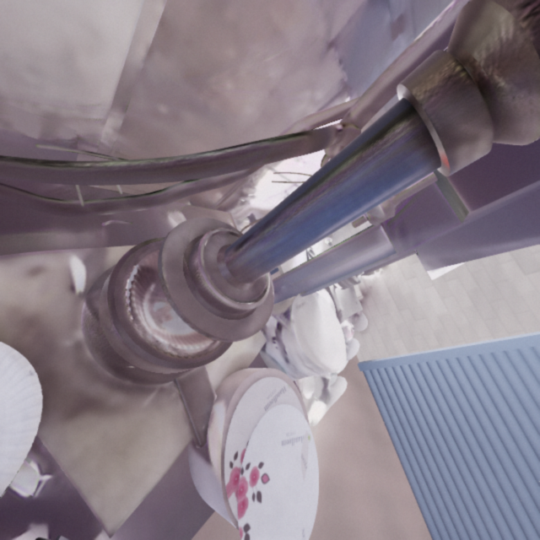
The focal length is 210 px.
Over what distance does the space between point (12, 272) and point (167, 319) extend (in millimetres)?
185

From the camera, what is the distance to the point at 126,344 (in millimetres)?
239

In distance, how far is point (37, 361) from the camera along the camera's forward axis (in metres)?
0.242

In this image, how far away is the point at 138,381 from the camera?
0.965 ft

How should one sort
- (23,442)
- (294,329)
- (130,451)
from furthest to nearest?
1. (294,329)
2. (130,451)
3. (23,442)

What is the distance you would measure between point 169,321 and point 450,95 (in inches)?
13.89

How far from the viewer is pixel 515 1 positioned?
8.4cm

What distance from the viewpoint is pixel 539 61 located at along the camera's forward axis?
8.4 centimetres

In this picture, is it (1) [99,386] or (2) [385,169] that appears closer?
(2) [385,169]

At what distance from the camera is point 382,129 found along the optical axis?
0.421ft

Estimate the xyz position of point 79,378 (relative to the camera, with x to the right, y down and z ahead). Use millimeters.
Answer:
(-236, 135, 261)

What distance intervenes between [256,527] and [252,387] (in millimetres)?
166

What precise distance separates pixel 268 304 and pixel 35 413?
0.777 feet

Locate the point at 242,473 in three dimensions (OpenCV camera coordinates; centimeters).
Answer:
(-3.8, 28.5, 29.5)

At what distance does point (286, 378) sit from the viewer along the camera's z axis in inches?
16.96

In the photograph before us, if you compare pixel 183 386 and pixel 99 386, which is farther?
pixel 183 386

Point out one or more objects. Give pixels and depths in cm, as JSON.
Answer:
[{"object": "white paper disc", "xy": [274, 456], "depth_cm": 34.2}, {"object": "press ram", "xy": [228, 285], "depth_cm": 22.6}]

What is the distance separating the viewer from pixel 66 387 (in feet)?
0.822
